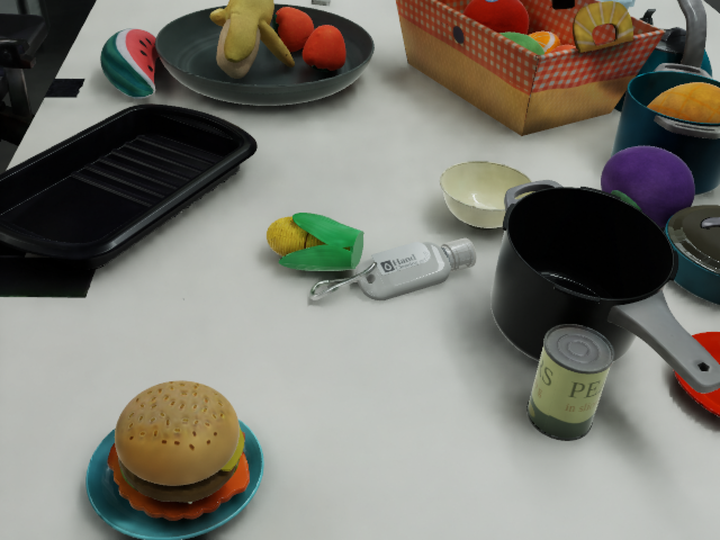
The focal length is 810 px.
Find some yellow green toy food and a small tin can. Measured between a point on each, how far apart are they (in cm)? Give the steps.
Yellow green toy food: at (344, 251), depth ≈ 61.7 cm
Small tin can: at (559, 414), depth ≈ 50.3 cm
Offset across the image ≈ 17.2 cm
Depth offset = 61.7 - 50.3 = 11.4 cm
Total distance = sqrt(offset across the image^2 + depth offset^2) = sqrt(17.2^2 + 11.4^2) = 20.6 cm
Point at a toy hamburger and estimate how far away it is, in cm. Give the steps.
Position in the image: (183, 420)
Edge pixels: (113, 477), (239, 425)
Apparent size = sqrt((239 - 113)^2 + (477 - 425)^2) = 136 px
Real size ≈ 7.7 cm
Distance from the camera = focal length * real size / apparent size = 810 * 7.7 / 136 = 45.9 cm
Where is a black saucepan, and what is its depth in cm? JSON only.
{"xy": [559, 236], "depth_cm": 61.6}
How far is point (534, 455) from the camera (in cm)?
50.4
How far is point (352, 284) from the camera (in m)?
0.634
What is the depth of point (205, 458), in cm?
42.1
